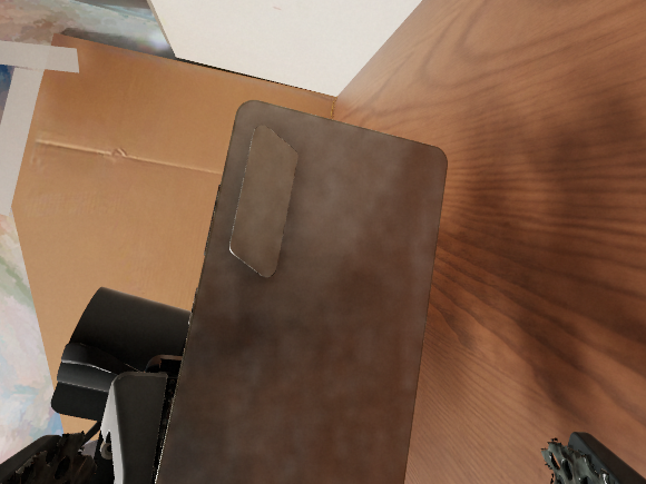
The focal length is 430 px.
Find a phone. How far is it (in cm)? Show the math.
Location: (358, 221)
Opposite edges: (182, 358), (416, 394)
Apparent size = √((416 − 182)² + (394 − 358)²) = 237 px
Actual size ≈ 7.3 cm
Distance from the camera = focal length × actual size ÷ apparent size = 430 × 7.3 ÷ 237 = 13.2 cm
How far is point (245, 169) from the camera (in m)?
0.128
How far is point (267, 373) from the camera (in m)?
0.126
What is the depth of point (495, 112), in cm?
31.8
